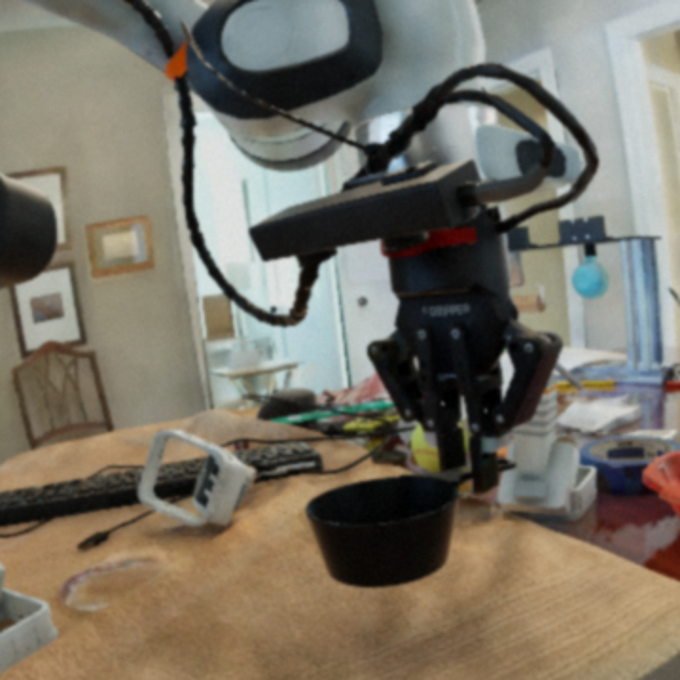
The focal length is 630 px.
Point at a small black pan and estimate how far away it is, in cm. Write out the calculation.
Pixel: (413, 533)
Endpoints: (316, 542), (454, 522)
Span in pixels = √((454 − 316)² + (542 − 522)²) = 139 px
Physical span ≈ 7.4 cm
Depth = focal length × physical span / span in pixels = 630 × 7.4 / 139 = 33.5 cm
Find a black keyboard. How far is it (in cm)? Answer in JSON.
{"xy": [110, 491], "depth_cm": 66.1}
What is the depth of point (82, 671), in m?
0.328
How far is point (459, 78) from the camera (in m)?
0.211
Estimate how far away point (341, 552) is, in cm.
31.5
